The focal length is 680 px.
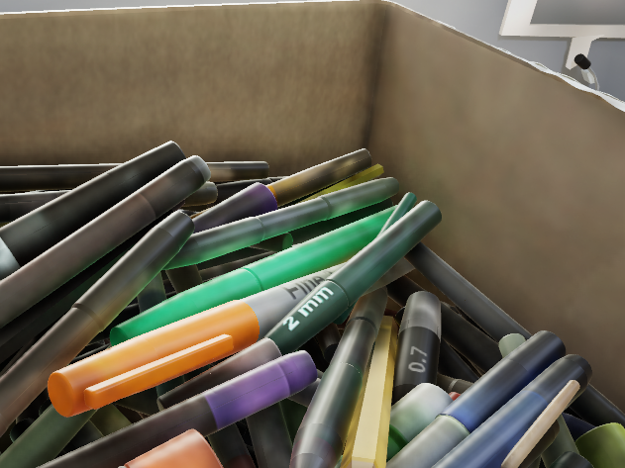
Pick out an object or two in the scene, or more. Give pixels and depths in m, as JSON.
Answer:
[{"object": "dark pen", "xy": [108, 231], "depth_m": 0.171}, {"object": "dark green marker", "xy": [336, 302], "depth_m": 0.179}, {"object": "orange marker", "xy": [189, 338], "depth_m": 0.154}]

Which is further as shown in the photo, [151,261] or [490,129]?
[490,129]

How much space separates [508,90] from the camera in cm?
20.3

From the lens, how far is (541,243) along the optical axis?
8.11 inches

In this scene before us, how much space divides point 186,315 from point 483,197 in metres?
0.105

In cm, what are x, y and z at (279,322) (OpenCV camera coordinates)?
(-0.8, 2.3, 17.5)

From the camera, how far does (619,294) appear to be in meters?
0.188

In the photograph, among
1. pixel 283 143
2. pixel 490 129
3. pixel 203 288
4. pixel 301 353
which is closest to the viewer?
pixel 301 353

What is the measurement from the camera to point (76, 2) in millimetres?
1833

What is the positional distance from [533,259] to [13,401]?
149 mm

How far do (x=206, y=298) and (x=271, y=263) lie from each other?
0.025 meters

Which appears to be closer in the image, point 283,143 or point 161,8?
point 161,8

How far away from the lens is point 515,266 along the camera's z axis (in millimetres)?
216

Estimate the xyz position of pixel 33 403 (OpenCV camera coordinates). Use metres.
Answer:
(-0.074, 0.045, 0.182)

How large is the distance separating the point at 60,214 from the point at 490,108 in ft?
0.423

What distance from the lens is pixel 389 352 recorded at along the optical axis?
0.602 ft

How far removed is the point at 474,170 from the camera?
0.222 m

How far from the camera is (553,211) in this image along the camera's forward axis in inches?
7.87
